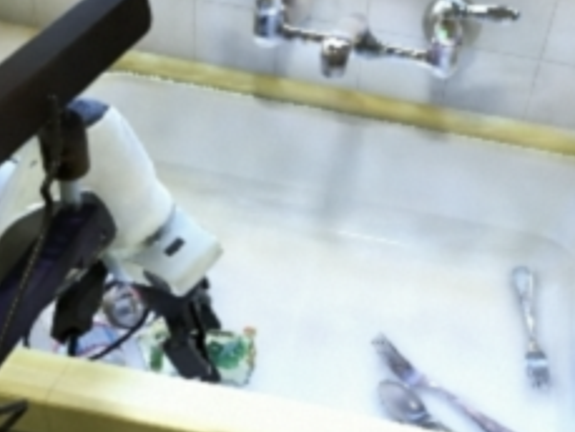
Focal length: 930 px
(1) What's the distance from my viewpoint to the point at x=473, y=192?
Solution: The point at x=473, y=192 sits about 1.204 m away.
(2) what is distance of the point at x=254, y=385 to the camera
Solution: That's 1.063 m.
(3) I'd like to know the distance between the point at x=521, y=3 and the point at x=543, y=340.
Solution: Around 0.409 m.
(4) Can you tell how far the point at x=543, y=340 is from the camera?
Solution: 1.135 m or so.
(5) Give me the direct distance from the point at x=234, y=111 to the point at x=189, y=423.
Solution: Somewhere around 0.536 m.
